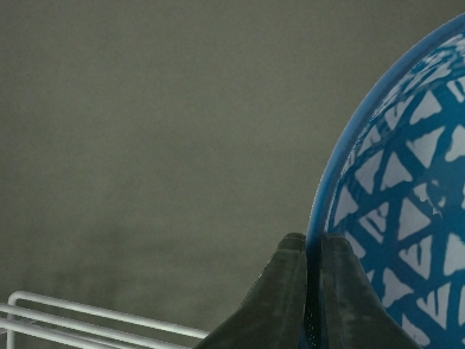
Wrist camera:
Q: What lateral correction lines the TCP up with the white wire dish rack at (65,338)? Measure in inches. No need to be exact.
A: Left: 4 in
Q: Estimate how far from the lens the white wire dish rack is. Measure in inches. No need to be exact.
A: 11 in
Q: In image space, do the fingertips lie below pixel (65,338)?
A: No
